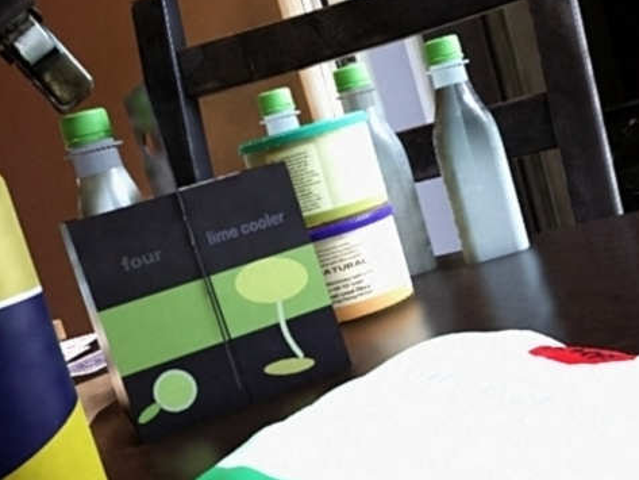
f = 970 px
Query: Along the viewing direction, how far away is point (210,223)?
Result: The range from the camera to point (210,223) is 48.0 cm.
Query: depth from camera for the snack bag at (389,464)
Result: Measured from the camera, the snack bag at (389,464) is 26.2 cm away.
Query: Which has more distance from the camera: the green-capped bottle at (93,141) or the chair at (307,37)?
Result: As for the chair at (307,37) and the green-capped bottle at (93,141), the farther away is the chair.
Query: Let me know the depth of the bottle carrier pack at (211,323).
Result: The depth of the bottle carrier pack at (211,323) is 48.1 cm.
